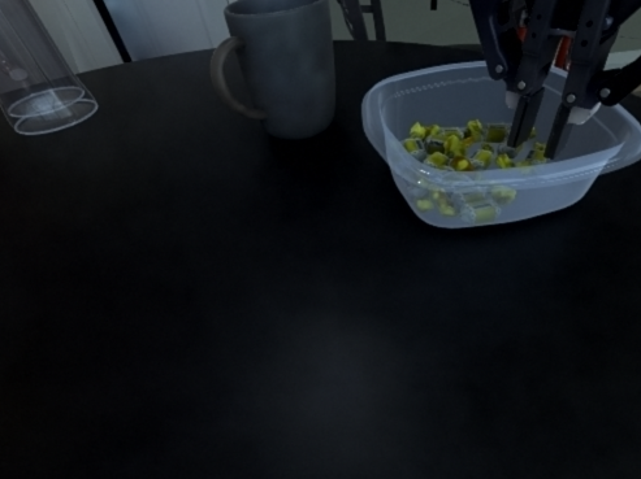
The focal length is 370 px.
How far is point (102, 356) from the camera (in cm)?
21.4
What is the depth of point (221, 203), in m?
0.31
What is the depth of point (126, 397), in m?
0.20
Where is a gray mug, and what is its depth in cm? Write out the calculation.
Pixel: (295, 108)
Edge pixels: (210, 69), (334, 62)
Apparent size = √((334 - 210)² + (69 - 62)²) = 124 px
True size ≈ 10.7 cm
Distance from the camera = focal length · true size / apparent size = 370 · 10.7 / 124 = 31.9 cm
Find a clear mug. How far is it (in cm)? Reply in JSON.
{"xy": [42, 94], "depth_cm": 41.5}
